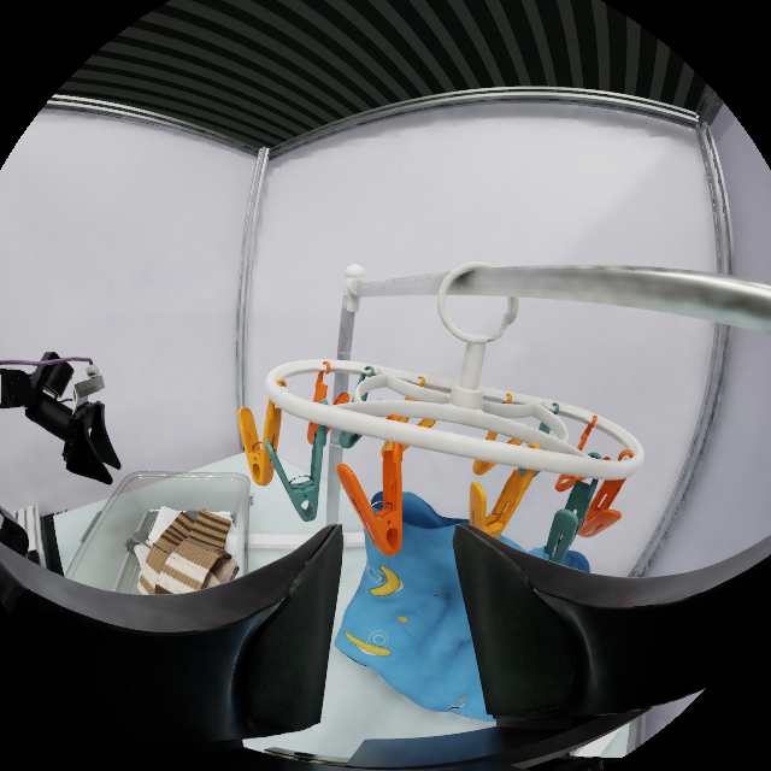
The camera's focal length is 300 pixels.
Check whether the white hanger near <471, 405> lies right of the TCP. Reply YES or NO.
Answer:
YES
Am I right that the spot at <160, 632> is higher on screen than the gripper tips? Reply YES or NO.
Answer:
NO
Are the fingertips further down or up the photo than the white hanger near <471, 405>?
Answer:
down
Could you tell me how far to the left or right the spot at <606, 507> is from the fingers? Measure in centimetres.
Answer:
right by 16.7 centimetres
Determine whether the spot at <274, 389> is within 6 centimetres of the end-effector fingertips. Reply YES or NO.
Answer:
NO
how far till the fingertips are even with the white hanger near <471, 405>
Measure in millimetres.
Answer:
around 107 millimetres
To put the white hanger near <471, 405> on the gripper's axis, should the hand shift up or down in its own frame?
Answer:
down
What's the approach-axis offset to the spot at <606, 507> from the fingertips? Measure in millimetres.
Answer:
around 41 millimetres
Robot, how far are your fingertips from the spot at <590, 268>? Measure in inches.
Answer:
around 5.4 inches
